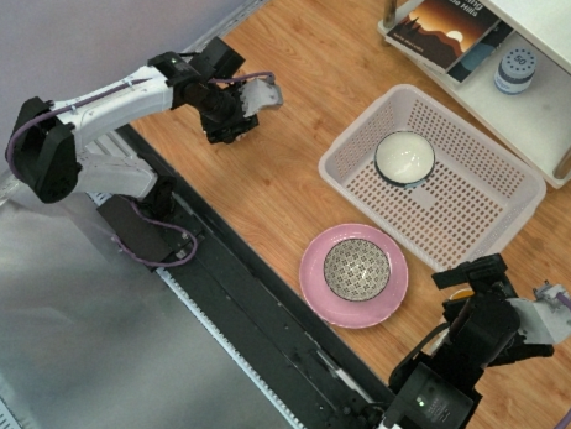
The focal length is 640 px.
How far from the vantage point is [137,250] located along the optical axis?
1.23m

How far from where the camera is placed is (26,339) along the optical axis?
119.5cm

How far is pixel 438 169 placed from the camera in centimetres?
127.2

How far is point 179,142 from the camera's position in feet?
4.40

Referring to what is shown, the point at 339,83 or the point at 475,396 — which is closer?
the point at 475,396

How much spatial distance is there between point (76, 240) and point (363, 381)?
61.8cm

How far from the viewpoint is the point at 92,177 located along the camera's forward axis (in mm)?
983

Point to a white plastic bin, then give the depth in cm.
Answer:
[520,194], 118.4 cm

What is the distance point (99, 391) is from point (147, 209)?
33.6 centimetres

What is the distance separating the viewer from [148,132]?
4.446ft

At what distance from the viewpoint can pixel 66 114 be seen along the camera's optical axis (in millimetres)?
880

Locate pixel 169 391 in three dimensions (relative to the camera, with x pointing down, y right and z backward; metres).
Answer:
(0.313, -0.205, -1.141)

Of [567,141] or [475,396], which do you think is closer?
[475,396]

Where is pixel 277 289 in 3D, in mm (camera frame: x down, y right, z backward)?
(142, -15, -1213)

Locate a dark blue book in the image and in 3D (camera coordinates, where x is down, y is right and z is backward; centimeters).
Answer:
(481, 52), at (-32.7, 39.6, -127.8)

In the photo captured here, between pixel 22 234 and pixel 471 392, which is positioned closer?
pixel 471 392

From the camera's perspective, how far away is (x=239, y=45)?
1425 mm

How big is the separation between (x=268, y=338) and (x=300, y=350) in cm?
6.2

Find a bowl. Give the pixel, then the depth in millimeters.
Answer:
(415, 163), 1258 millimeters

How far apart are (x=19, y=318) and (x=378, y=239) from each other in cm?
69.7
